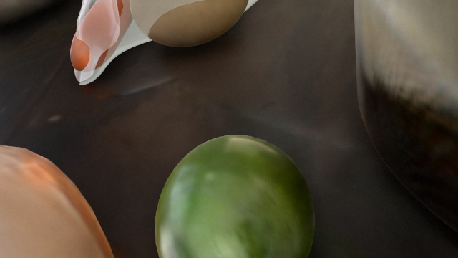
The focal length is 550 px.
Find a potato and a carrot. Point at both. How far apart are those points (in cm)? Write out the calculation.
Potato: pixel (205, 16), depth ≈ 26.7 cm
Carrot: pixel (80, 50), depth ≈ 26.7 cm
Offset in the image plane ≈ 6.3 cm
Depth offset = 26.7 − 26.7 = 0.0 cm
Straight-line distance = √(offset in the image plane² + depth offset²) = √(6.3² + 0.0²) = 6.3 cm
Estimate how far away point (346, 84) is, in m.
0.240
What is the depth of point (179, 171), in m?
0.150
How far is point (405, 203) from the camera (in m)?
0.180
